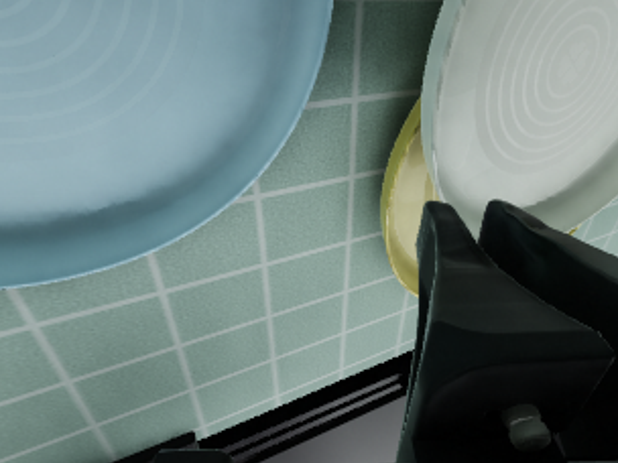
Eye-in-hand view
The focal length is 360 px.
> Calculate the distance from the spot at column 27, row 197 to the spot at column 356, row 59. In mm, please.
127 millimeters
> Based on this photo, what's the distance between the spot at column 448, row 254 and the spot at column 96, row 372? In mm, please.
174 millimeters
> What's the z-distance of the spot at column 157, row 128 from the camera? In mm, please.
124 millimeters
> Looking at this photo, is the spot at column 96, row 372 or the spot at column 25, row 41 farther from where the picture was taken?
the spot at column 96, row 372
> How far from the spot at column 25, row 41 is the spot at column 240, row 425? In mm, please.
326 millimeters
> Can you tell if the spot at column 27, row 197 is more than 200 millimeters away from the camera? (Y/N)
N
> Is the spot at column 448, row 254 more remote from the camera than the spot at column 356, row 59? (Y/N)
N
